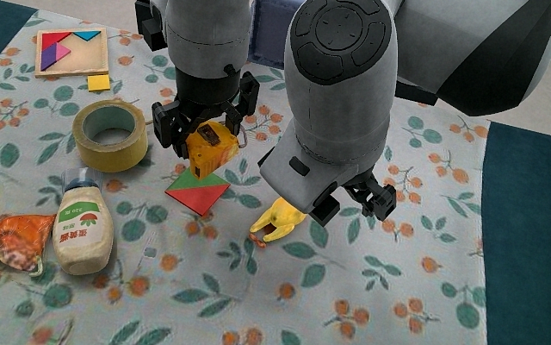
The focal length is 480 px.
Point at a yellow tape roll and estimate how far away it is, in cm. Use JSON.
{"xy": [135, 147], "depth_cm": 71.1}
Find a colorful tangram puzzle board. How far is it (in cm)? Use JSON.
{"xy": [81, 53], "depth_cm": 86.4}
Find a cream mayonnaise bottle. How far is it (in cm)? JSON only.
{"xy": [92, 234], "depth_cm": 62.0}
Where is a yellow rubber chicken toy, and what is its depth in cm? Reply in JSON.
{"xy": [277, 212], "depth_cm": 68.5}
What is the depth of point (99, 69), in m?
0.839
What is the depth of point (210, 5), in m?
0.435
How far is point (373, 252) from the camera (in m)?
0.703
